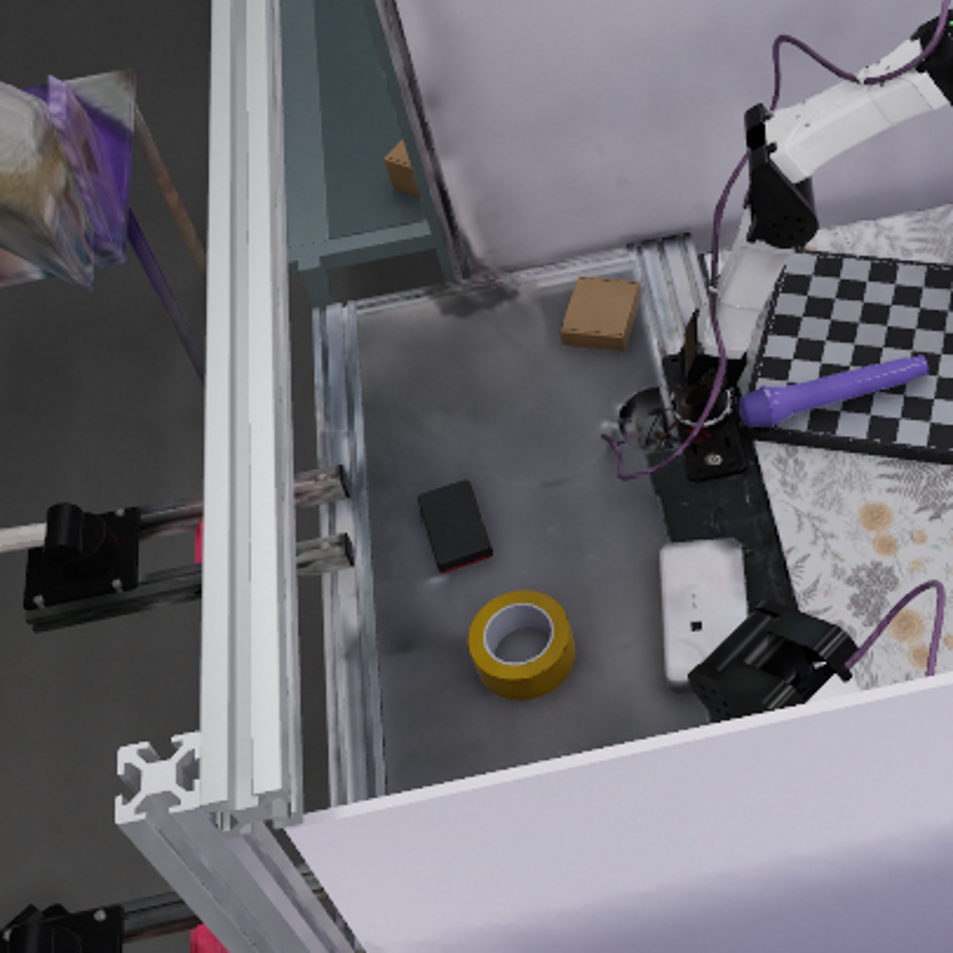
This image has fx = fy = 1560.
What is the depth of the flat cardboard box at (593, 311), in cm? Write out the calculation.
Actual span ≈ 8.7 cm
Endpoints: (568, 309), (634, 316)
Span in pixels = √((634 − 568)² + (316 − 309)²) = 66 px
Depth = focal length × actual span ÷ span in pixels = 1560 × 8.7 ÷ 66 = 205.6 cm
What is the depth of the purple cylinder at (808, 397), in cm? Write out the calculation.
Actual span ≈ 23.7 cm
Endpoints: (739, 411), (927, 374)
Span in pixels = √((927 − 739)² + (411 − 374)²) = 192 px
Depth = focal length × actual span ÷ span in pixels = 1560 × 23.7 ÷ 192 = 192.6 cm
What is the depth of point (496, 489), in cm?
188.4
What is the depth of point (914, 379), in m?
1.902
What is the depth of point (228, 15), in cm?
83.5
